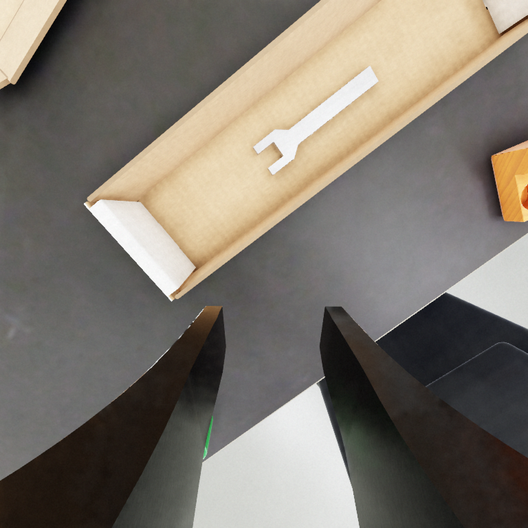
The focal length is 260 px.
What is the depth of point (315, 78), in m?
0.165
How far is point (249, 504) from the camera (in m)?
1.376
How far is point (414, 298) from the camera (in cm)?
20.5
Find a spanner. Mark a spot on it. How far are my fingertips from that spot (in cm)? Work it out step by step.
Where the fingertips would meet: pixel (273, 327), depth ≈ 9.8 cm
Spanner: pixel (367, 75), depth ≈ 16.2 cm
Ahead = object depth - fingertip depth = 16.2 - 9.8 = 6.4 cm
Right of the fingertips ≈ 6.2 cm
Down from the fingertips ≈ -14.3 cm
Total distance = √(ahead² + right² + down²) = √(6.4² + 6.2² + (-14.3)²) = 16.8 cm
